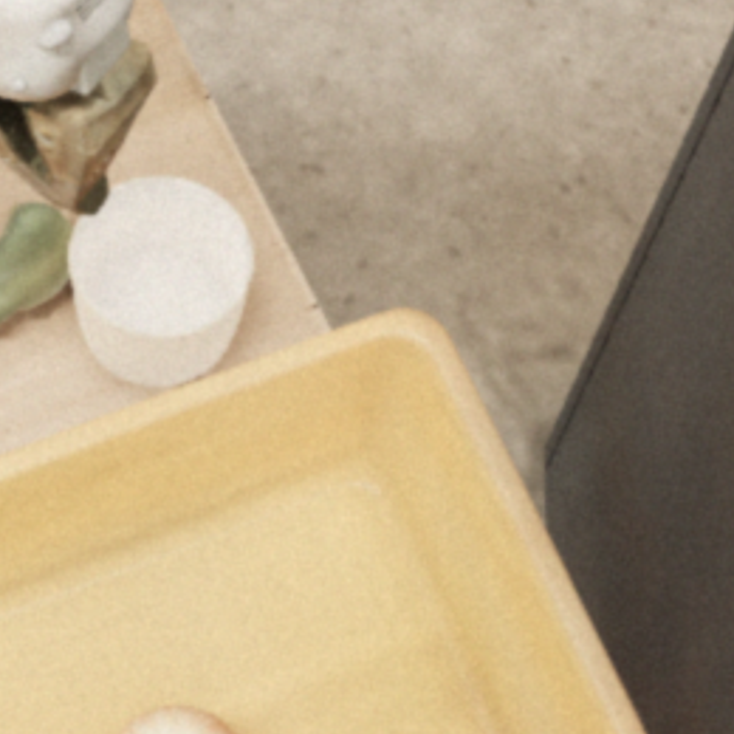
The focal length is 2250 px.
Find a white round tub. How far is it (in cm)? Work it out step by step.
Location: (139, 323)
Opposite edges: (160, 175), (160, 386)
Apparent size = 386 - 175 = 211 px
Physical size: about 11.3 cm
Distance = focal length * physical size / apparent size = 2250 * 11.3 / 211 = 120.5 cm
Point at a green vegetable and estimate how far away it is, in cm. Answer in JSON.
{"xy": [32, 241], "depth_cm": 119.7}
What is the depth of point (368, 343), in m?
1.097
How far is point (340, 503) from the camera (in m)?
1.193
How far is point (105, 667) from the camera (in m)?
1.139
